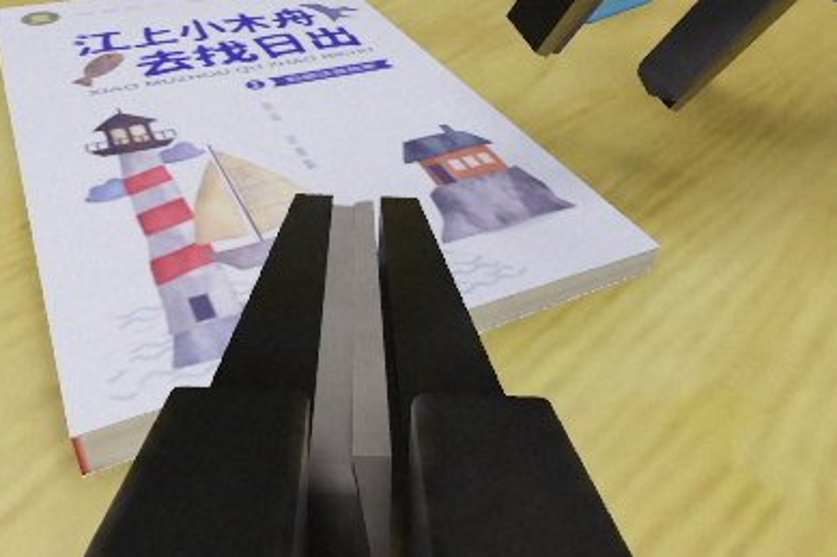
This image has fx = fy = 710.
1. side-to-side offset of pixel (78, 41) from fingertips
Around 10.1 cm to the left.
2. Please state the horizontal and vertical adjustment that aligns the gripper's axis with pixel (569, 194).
Shift 6.0 cm to the right and 3.2 cm down.
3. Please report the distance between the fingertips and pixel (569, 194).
It measures 13.6 cm.
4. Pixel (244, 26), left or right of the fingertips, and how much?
Should be 4.3 cm to the left.
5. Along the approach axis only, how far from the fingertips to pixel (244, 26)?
Something like 21.4 cm.
